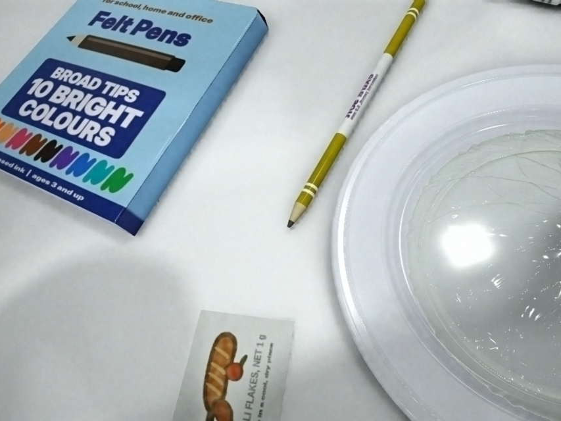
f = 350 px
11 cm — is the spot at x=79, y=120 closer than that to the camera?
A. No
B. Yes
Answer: A.
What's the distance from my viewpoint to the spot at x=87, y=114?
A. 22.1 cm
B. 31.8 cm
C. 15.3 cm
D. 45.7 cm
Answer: A.
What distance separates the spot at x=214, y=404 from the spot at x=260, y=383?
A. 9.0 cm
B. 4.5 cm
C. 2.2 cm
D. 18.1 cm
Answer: C.
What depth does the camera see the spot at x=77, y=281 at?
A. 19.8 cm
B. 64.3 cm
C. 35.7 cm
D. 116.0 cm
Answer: A.
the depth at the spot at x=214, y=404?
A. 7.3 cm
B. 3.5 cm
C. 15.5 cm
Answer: C.
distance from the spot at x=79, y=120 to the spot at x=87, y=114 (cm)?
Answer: 0.6 cm
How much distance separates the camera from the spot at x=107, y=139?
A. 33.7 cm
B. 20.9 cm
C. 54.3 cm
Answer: B.
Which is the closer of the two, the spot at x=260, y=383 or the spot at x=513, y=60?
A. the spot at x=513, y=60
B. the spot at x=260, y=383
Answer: B.
